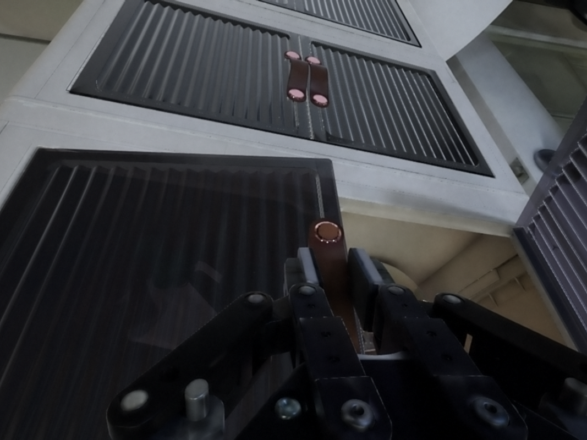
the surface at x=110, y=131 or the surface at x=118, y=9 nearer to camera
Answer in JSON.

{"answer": "surface at x=110, y=131"}

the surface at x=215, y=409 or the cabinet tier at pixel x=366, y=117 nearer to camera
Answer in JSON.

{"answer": "surface at x=215, y=409"}

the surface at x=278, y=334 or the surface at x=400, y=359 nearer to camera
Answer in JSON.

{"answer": "surface at x=400, y=359"}

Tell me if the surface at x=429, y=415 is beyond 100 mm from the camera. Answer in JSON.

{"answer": false}

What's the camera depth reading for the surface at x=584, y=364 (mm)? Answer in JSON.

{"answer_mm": 92}

